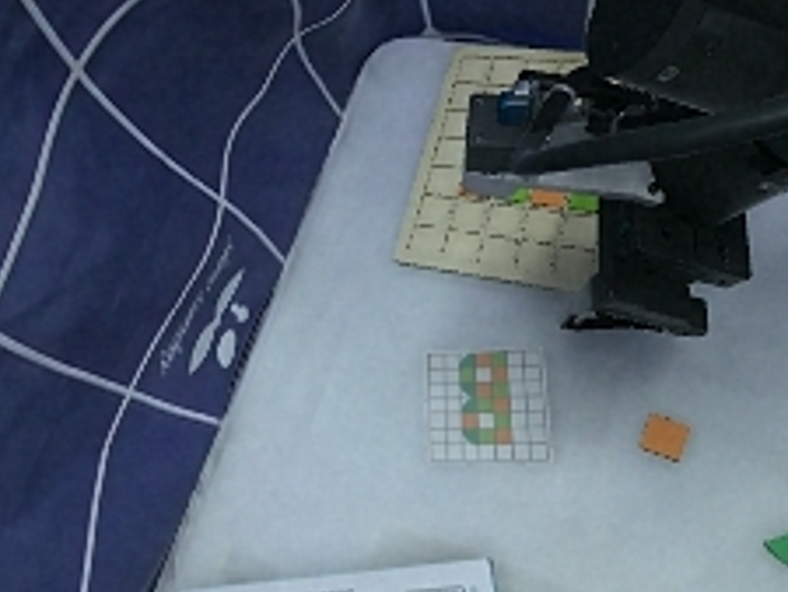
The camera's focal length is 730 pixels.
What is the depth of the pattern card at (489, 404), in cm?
52.8
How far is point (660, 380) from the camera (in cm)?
52.0
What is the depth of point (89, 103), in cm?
41.2
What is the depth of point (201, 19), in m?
0.449
